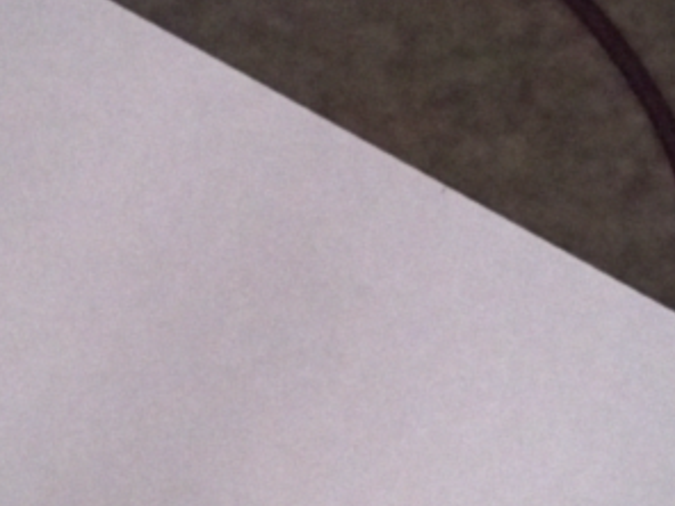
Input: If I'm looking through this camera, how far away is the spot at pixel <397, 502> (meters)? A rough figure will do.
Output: 2.6
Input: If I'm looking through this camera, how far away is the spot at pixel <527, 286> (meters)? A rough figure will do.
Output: 2.7
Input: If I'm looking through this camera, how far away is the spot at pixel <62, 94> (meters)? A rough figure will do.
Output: 2.7
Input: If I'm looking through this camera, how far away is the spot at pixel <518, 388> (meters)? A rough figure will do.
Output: 2.7
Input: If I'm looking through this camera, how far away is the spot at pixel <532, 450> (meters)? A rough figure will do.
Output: 2.7
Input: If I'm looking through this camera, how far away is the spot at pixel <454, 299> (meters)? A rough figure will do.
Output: 2.7
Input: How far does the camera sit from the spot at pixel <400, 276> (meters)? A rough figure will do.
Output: 2.7
